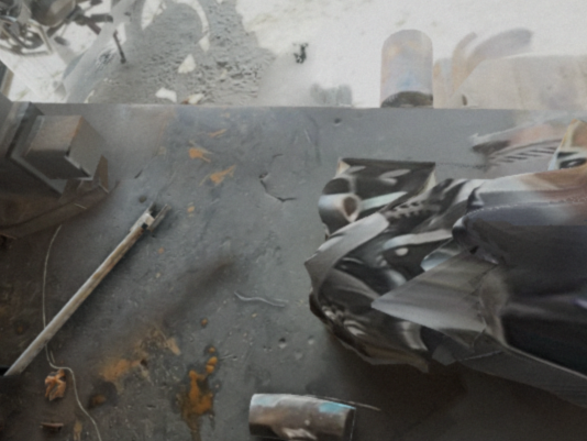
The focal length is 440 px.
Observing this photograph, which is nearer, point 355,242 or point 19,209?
point 355,242

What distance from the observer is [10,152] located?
58.4 centimetres

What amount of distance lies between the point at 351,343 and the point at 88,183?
46.6 centimetres

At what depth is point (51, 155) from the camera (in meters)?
0.589

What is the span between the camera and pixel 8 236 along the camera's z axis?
26.93 inches

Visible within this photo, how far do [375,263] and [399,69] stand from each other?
0.816 metres

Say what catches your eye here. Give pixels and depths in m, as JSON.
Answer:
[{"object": "steel hammer", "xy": [294, 423], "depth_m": 0.466}, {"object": "pale cylinder", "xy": [397, 56], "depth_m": 1.139}, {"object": "crumpled orange-brown scrap", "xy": [55, 384], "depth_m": 0.572}, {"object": "long metal rod", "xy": [77, 300], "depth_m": 0.607}]

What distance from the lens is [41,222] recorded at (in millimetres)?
675

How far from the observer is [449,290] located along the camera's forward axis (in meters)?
0.364

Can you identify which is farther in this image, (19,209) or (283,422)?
(19,209)

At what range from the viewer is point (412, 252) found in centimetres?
43.6

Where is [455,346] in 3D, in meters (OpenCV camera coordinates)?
(0.151, 0.117, 0.408)

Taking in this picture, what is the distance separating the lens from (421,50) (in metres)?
1.139

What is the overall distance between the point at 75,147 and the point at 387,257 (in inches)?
17.29

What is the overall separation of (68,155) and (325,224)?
351mm

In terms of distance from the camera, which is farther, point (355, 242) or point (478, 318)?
point (355, 242)

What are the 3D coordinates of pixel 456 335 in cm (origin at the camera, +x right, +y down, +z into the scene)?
(14.0, 9.8, 37.6)

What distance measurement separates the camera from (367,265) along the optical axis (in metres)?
0.444
